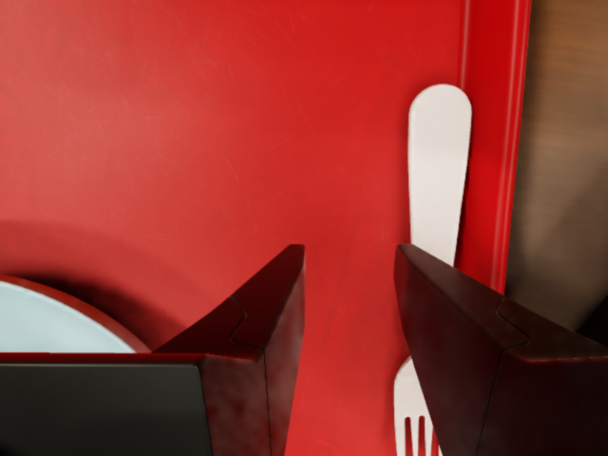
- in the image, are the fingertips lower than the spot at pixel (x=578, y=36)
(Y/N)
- Y.
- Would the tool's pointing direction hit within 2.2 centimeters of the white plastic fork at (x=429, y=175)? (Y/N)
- N
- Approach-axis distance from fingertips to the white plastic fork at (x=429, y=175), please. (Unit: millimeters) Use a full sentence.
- To be level with the white plastic fork at (x=429, y=175), the gripper must still advance 51 millimeters.
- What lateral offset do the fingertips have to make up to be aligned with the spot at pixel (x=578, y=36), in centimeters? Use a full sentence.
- Seen from the wrist camera, the spot at pixel (x=578, y=36) is offset from the fingertips by 8.5 centimeters right.
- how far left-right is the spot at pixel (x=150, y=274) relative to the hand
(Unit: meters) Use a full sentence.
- Measured left/right from the fingertips, the spot at pixel (x=150, y=274) sits 0.075 meters left.
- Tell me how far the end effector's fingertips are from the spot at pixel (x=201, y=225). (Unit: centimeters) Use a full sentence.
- From the fingertips, the distance to the spot at pixel (x=201, y=225) comes to 7.6 centimeters.
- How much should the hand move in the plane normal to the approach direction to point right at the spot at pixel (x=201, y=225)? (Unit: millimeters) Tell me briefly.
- The gripper should go 53 millimeters left and 14 millimeters down.
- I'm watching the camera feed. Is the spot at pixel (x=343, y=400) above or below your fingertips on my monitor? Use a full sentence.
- The spot at pixel (x=343, y=400) appears below the fingertips in the camera image.
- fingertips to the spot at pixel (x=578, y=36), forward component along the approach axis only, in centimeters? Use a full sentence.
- Ignoring sideways offset, the spot at pixel (x=578, y=36) is ahead of the fingertips along the gripper's pointing direction by 7.1 centimeters.
